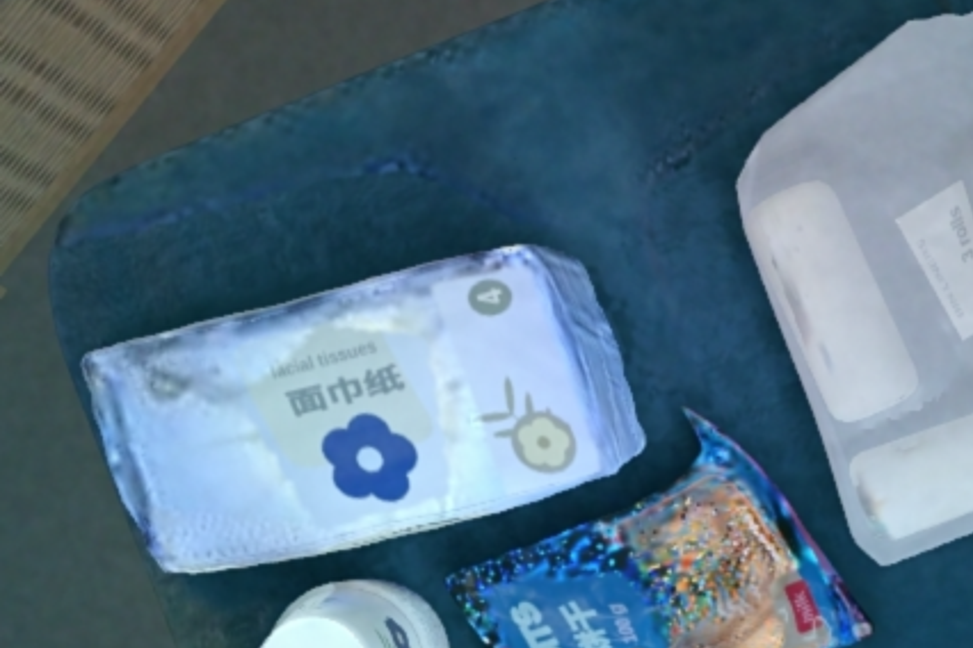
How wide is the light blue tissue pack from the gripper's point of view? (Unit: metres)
0.11 m
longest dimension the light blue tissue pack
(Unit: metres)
0.23 m
